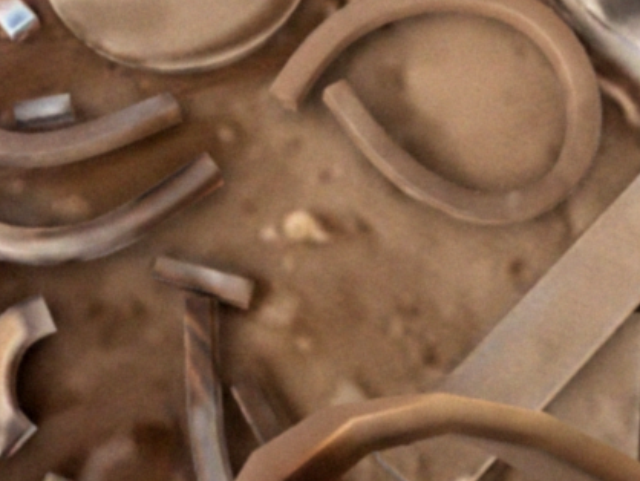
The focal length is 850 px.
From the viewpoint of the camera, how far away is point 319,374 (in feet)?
0.844

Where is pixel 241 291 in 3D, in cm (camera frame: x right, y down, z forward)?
(-2.4, 1.6, 25.6)

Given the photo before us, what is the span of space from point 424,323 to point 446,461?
1.71 inches

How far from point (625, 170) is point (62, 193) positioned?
18.1 cm

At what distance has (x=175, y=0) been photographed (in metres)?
0.291

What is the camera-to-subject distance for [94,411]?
24.8 centimetres

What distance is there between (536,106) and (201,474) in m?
0.160

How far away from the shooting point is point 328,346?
0.853 feet

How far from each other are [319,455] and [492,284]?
0.187 metres

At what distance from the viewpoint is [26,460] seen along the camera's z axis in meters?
0.242

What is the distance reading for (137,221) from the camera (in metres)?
0.258

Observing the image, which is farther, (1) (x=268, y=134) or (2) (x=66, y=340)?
(1) (x=268, y=134)

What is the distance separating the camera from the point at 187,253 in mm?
265

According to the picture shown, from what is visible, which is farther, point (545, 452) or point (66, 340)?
point (66, 340)

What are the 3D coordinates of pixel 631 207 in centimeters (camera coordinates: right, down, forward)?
(9.5, -1.0, 27.4)

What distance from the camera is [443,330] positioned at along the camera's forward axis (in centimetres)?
26.4

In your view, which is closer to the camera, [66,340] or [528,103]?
[66,340]

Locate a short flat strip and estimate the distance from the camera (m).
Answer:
(538, 369), 0.251 m
